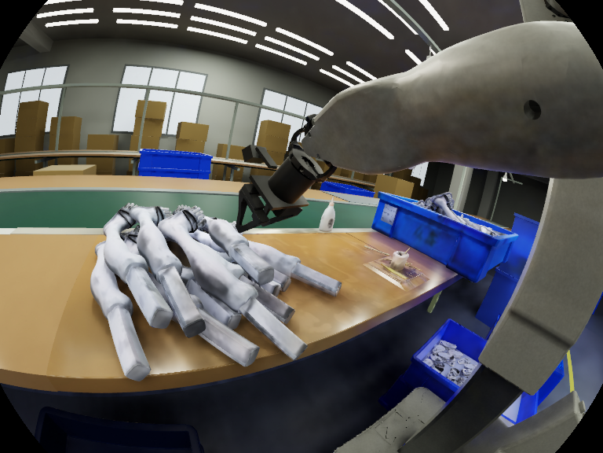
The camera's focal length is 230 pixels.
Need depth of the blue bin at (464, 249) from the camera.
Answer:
22.0 inches
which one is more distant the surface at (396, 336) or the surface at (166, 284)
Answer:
the surface at (396, 336)
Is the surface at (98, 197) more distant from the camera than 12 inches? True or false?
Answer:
true
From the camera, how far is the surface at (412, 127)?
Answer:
6.0 inches
